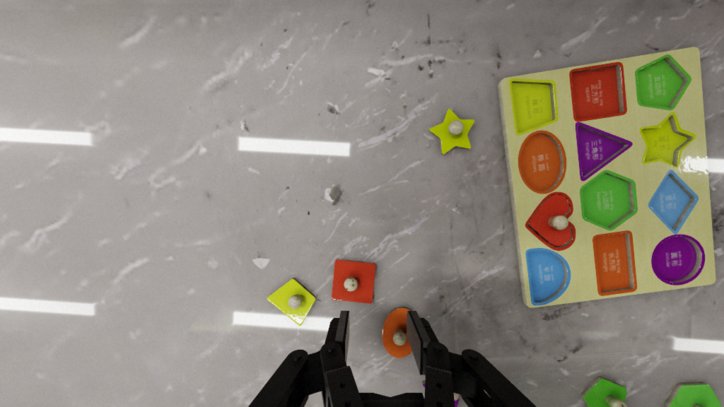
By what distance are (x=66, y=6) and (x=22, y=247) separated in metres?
0.251

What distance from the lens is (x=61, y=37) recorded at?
209mm

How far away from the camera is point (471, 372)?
0.112m

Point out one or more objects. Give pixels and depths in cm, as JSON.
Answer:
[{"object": "puzzle board", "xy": [624, 170], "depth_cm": 19.7}]

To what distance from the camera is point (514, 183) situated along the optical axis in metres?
0.200

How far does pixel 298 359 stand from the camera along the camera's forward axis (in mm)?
116

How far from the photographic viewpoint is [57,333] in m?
0.225

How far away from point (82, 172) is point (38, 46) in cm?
13.1

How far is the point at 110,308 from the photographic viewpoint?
0.222 m

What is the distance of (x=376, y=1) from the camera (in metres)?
0.201

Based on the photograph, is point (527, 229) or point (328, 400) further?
point (527, 229)

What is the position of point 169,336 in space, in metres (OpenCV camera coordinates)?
(-0.204, 0.141, 0.222)

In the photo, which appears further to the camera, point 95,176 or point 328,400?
point 95,176

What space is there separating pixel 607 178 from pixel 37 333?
608 millimetres

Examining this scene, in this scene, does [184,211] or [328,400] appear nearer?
[328,400]

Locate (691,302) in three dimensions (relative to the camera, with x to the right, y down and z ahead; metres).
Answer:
(0.327, 0.098, 0.208)

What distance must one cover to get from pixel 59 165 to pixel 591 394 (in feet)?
1.938

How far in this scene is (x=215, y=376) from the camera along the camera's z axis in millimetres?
223
